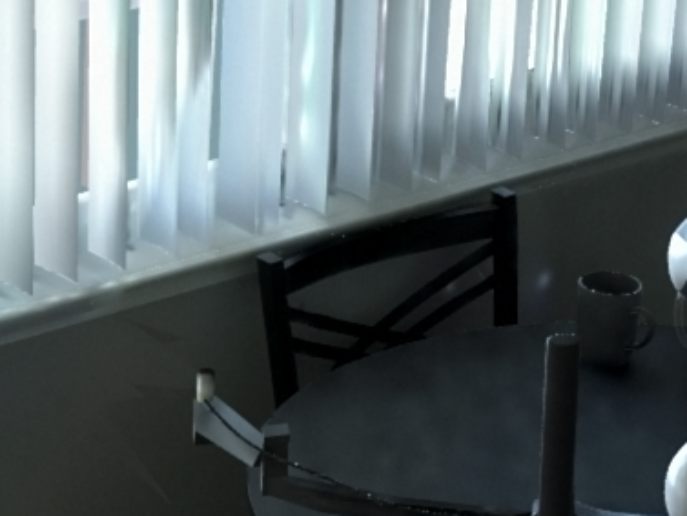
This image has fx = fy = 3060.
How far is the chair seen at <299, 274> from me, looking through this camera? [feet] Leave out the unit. 13.5
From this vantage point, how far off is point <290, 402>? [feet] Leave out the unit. 13.0
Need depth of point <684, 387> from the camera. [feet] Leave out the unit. 13.3
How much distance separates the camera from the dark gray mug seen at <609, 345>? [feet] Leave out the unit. 13.4
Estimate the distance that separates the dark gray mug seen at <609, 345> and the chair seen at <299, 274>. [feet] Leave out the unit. 1.4
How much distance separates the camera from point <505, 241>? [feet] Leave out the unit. 14.1
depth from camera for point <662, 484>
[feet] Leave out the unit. 12.4
